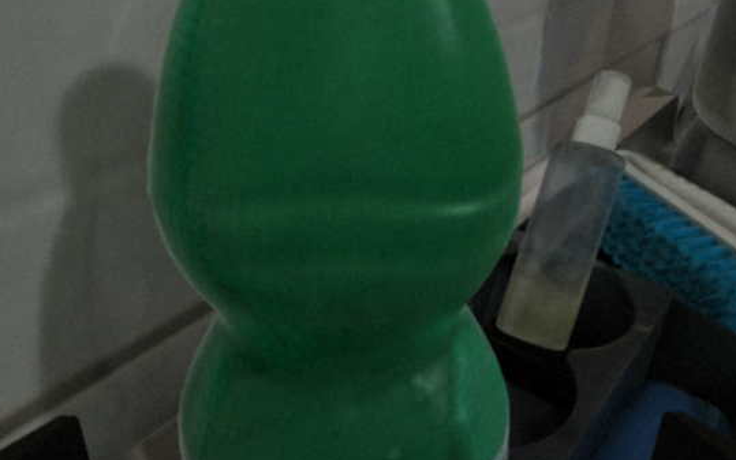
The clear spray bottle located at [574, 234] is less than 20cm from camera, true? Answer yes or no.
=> no
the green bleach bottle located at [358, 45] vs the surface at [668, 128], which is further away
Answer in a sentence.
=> In this photo, of the green bleach bottle located at [358, 45] and the surface at [668, 128], the more distant one is the surface at [668, 128].
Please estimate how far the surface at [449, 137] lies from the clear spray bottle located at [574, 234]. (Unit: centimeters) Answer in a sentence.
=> The Euclidean distance from the surface at [449, 137] to the clear spray bottle located at [574, 234] measures 24cm.
